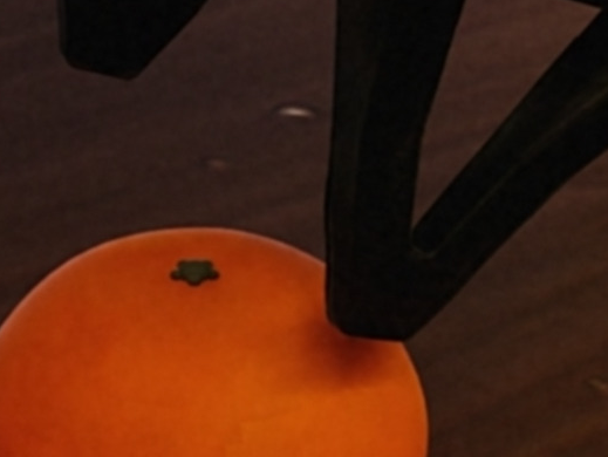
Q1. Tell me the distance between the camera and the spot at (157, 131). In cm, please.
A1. 61 cm

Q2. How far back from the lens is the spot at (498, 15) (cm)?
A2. 67 cm

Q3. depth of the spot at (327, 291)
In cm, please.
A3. 39 cm

